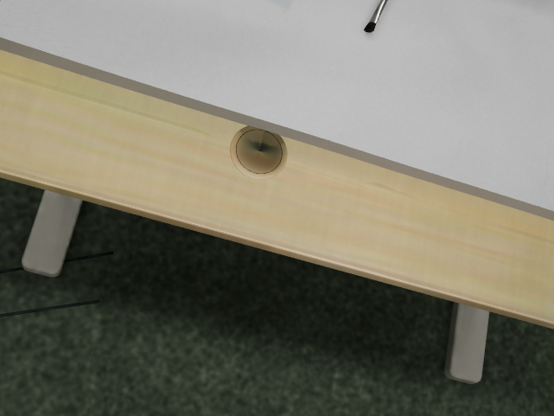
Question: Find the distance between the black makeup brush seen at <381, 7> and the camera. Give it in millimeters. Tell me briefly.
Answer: 780 mm or so.

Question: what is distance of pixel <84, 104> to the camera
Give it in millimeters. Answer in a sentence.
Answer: It's roughly 709 mm from the lens.

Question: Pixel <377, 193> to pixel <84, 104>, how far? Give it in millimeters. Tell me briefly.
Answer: ~274 mm

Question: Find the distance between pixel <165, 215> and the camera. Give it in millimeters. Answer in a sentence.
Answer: That's 696 mm.

